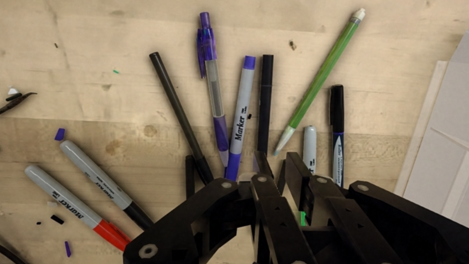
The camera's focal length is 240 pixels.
The light grey marker seen at (73, 152) appears at a camera distance of twenty-two centimetres.
Looking through the camera, point (326, 6) is about twenty-one centimetres away.
Moving straight along its axis, the tool tip reaches the level of point (352, 63) after seven centimetres.
